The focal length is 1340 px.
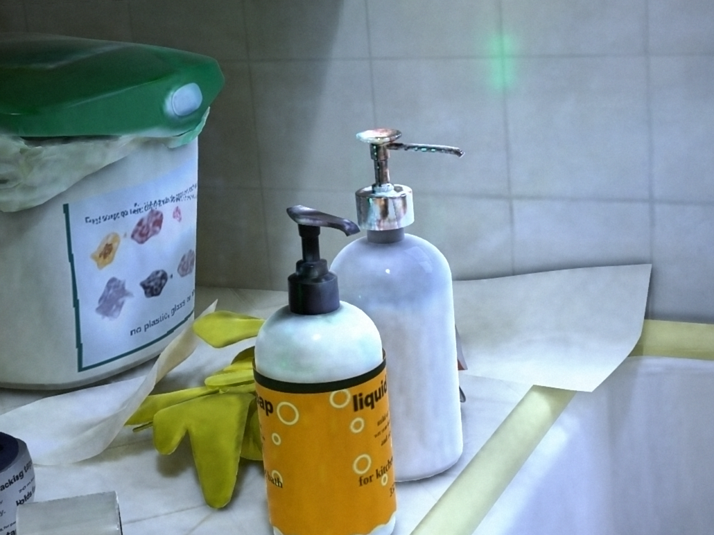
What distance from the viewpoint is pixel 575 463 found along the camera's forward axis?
89.9 cm

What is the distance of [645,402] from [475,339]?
133 millimetres

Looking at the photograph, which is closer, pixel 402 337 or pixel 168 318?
pixel 402 337

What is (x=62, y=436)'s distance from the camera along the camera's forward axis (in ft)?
2.92

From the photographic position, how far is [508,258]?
1056mm

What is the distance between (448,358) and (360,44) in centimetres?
36.3

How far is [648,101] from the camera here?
0.97 m

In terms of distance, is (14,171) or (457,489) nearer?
(457,489)

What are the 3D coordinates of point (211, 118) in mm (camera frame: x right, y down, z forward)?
(-122, -125, 1132)

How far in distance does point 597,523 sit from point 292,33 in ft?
1.47

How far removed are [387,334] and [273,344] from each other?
0.10 m

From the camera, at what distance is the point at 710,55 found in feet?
3.10

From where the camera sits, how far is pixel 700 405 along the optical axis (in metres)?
0.98

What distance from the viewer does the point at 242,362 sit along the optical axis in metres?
0.92

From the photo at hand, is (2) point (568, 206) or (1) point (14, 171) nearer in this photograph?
(1) point (14, 171)

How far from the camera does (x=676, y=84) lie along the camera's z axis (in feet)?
3.15

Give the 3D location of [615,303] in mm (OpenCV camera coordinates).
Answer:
(192, 27, 998)

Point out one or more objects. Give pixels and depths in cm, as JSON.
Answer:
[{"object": "paper towel", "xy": [59, 441], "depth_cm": 88.2}, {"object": "white bin", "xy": [55, 204], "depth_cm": 90.7}, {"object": "soap bottle", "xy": [301, 406], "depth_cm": 67.5}]
